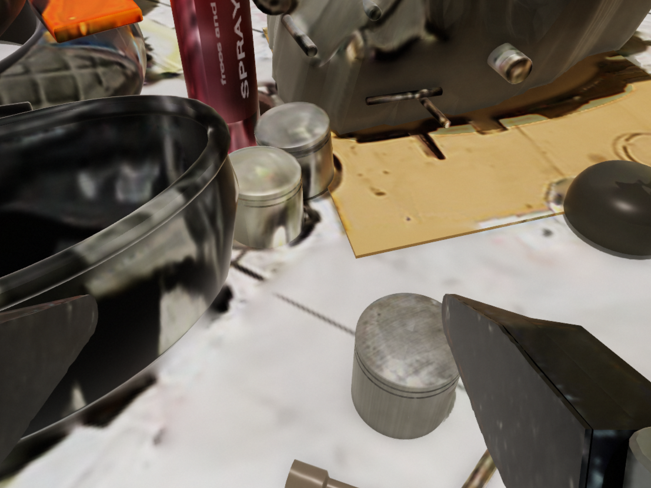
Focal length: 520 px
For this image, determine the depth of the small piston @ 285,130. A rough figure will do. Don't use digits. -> fifteen inches
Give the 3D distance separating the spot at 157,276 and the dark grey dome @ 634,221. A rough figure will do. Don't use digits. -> twelve inches
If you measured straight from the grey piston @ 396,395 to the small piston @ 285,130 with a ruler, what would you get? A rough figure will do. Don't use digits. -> eight inches
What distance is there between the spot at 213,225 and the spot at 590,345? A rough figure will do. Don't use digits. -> nine inches
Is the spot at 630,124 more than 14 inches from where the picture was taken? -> yes
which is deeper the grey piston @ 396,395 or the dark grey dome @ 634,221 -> the dark grey dome
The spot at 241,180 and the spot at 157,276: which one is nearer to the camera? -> the spot at 157,276
